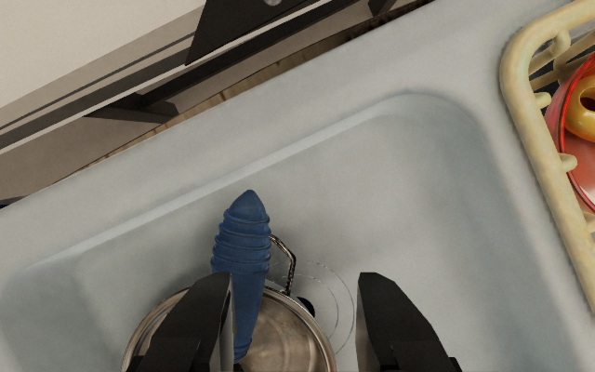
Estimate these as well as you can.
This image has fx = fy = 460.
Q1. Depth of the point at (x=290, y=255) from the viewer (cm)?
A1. Roughly 21.0 cm from the viewpoint.

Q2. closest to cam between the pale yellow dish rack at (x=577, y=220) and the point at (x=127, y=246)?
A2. The pale yellow dish rack at (x=577, y=220) sits closer.

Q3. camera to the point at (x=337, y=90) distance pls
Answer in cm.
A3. About 17.1 cm from the camera.

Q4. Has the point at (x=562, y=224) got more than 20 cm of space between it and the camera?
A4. no

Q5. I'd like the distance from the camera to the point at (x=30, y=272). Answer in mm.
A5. Around 192 mm.

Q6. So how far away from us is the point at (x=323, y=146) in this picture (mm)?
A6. Roughly 231 mm from the viewpoint.

